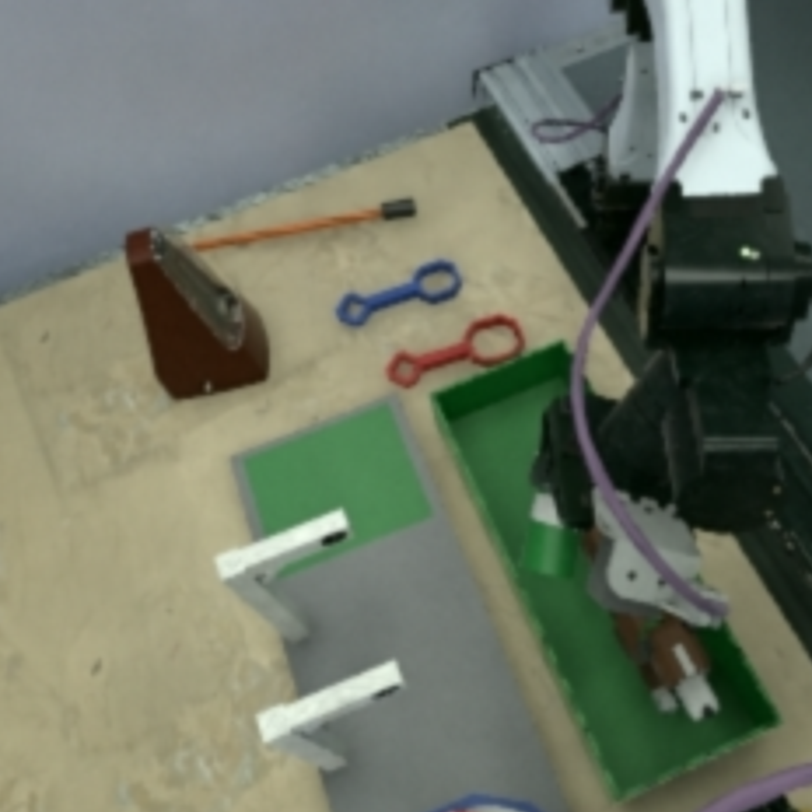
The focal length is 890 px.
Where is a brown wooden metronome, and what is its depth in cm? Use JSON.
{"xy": [194, 376], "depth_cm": 88.6}
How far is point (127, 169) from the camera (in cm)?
100.8
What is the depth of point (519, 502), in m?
0.83
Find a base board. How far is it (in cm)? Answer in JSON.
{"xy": [400, 729], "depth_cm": 73.4}
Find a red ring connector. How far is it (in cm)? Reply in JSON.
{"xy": [502, 320], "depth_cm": 91.5}
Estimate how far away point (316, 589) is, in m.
0.80
